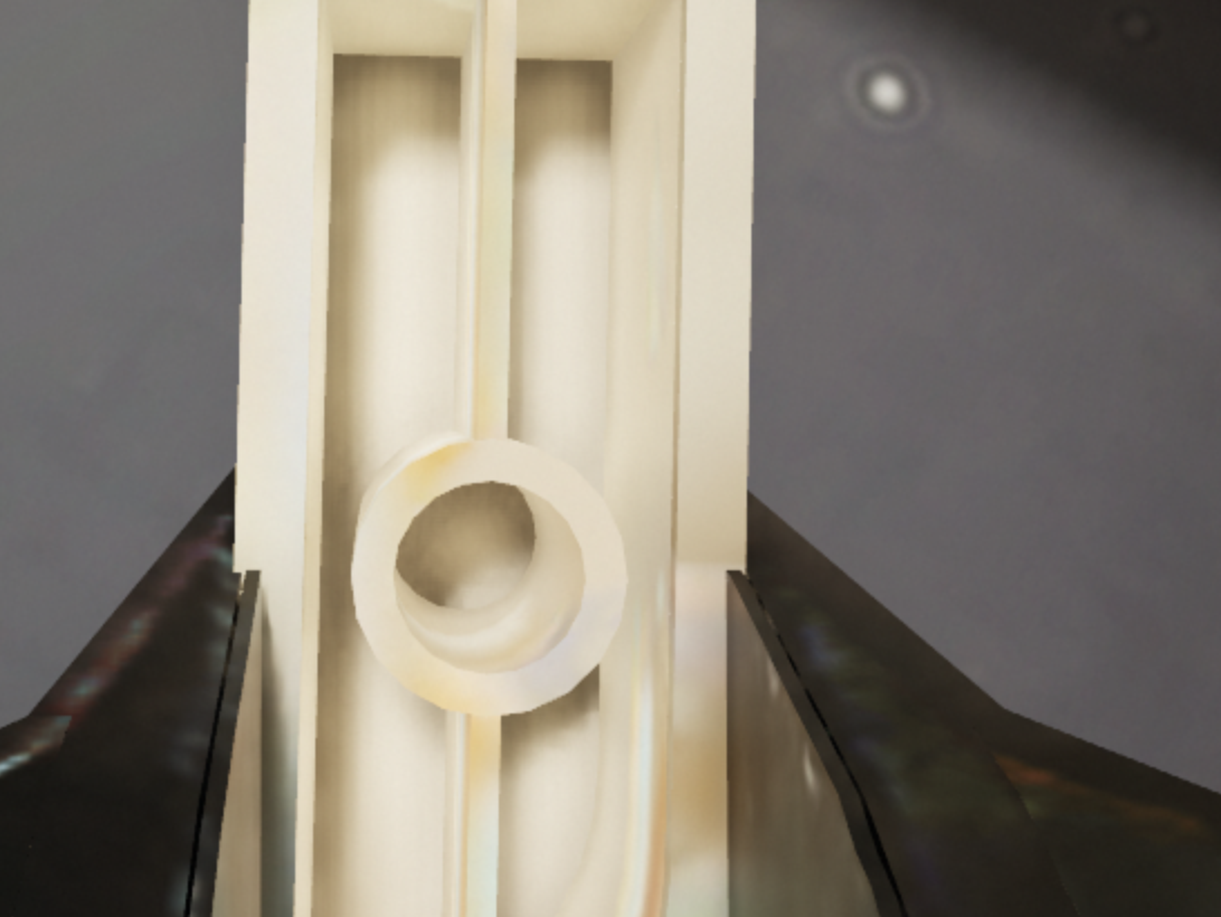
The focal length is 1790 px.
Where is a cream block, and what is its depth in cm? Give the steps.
Pixel: (495, 719)
Opposite edges: (235, 534), (746, 543)
Apparent size = √((746 − 235)² + (543 − 534)²) = 511 px
Actual size ≈ 2.1 cm
Distance = focal length × actual size / apparent size = 1790 × 2.1 / 511 = 7.4 cm
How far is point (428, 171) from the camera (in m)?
0.095
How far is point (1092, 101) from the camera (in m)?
0.176
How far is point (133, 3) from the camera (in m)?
0.179
